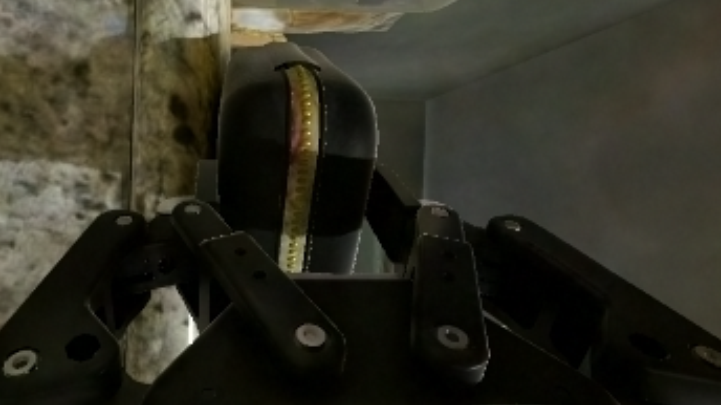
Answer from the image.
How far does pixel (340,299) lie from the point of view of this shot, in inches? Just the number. 3.7
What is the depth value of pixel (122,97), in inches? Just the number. 6.3
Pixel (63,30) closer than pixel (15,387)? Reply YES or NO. NO
